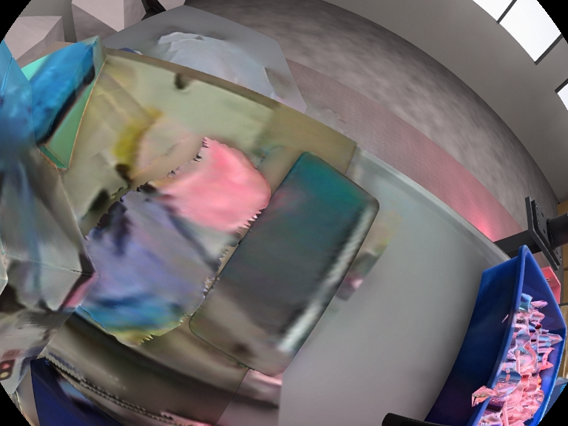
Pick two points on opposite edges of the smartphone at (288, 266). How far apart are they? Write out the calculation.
Actual size ≈ 7.4 cm
Edges: (244, 237), (333, 296)
Apparent size = √((333 − 244)² + (296 − 237)²) = 107 px
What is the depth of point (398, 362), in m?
0.145
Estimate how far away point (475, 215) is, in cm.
115.1
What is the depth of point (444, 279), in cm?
17.7
